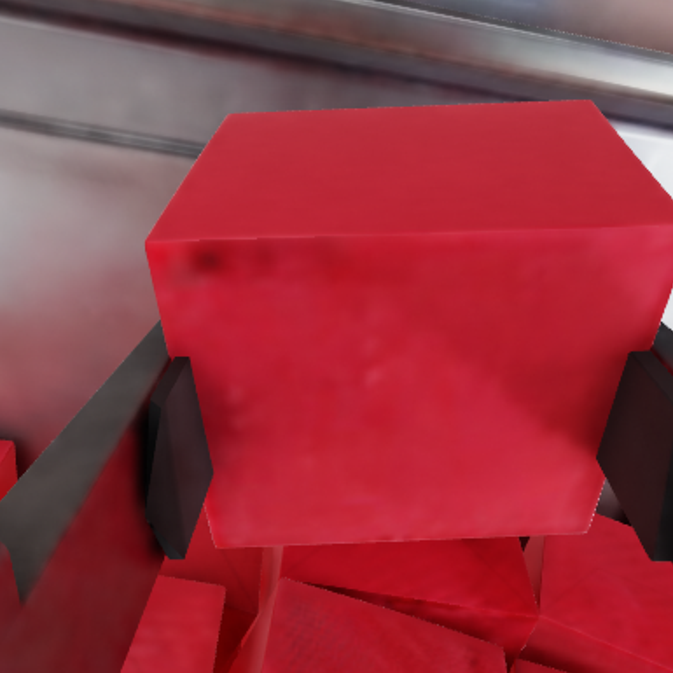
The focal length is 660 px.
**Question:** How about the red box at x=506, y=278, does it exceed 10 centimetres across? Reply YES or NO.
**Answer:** NO

